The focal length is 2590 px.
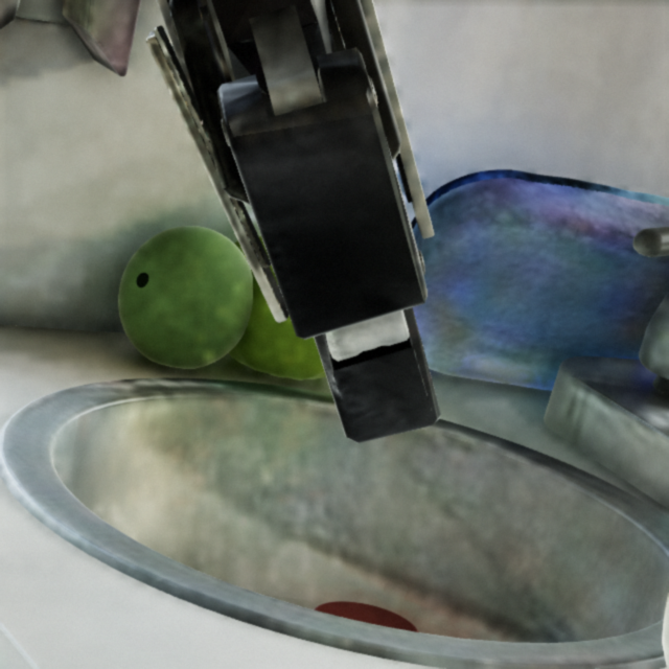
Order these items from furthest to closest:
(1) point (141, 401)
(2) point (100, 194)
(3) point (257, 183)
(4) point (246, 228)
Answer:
(2) point (100, 194) > (1) point (141, 401) > (4) point (246, 228) > (3) point (257, 183)

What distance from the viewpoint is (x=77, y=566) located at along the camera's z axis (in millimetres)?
507

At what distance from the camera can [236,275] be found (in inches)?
25.50

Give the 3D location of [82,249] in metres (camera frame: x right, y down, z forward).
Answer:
(-0.065, -0.022, 0.662)

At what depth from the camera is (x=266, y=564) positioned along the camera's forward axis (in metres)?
0.640

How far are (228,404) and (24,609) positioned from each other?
16.2 cm

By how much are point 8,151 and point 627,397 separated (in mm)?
168

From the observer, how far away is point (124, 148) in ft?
2.161

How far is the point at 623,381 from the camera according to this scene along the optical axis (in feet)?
2.214

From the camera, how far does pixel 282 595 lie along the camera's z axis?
25.12 inches

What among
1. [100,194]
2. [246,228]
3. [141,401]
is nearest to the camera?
[246,228]

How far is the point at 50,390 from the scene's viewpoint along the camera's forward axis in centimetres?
61.3

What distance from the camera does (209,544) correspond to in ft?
2.081

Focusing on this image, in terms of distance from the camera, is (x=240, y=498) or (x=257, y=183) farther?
(x=240, y=498)

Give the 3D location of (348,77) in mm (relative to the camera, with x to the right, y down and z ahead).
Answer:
(3, -46, 465)

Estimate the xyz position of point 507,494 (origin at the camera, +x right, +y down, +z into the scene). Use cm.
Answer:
(4.3, 4.0, 63.8)

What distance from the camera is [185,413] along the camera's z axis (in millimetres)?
629

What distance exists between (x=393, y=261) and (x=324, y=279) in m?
0.014

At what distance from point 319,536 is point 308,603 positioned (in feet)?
0.057

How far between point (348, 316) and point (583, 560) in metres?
0.147

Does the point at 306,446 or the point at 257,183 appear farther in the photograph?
the point at 306,446

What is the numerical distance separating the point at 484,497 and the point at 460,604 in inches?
1.08
